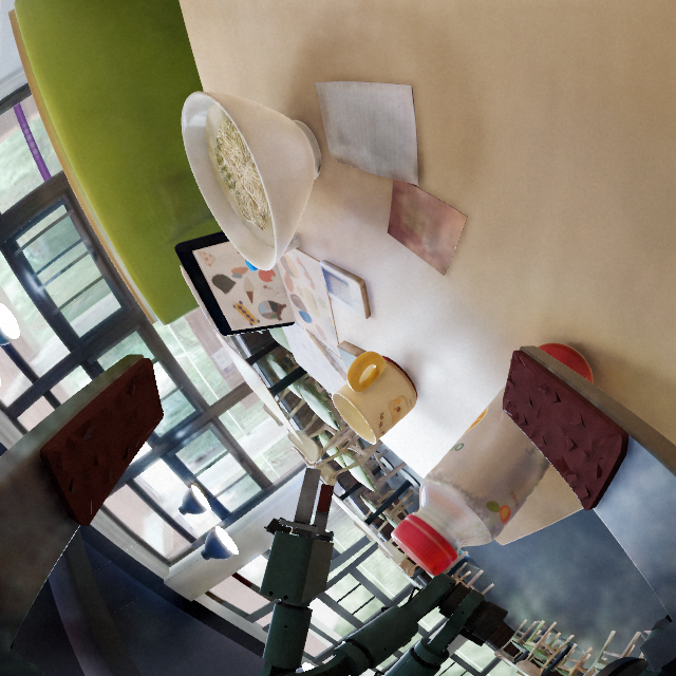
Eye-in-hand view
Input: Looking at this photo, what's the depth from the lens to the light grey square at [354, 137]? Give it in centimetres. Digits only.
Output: 26.6
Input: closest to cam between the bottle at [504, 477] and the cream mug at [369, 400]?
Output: bottle
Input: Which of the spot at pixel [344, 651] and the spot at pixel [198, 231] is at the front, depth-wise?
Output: spot at pixel [344, 651]
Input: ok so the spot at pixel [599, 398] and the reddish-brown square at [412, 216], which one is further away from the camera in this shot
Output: reddish-brown square at [412, 216]
